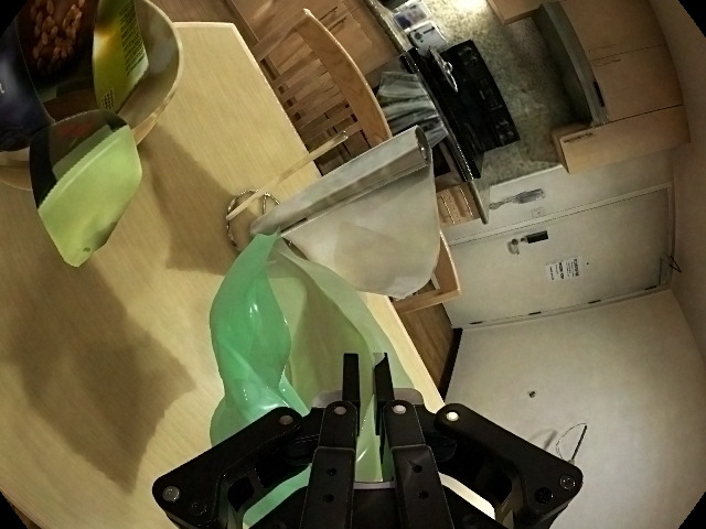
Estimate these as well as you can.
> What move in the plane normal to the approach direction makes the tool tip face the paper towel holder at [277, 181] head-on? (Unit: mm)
left 90, then up 98
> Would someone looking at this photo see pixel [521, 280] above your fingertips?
yes
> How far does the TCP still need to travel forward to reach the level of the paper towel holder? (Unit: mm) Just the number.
198
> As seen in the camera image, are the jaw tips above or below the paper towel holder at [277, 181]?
below
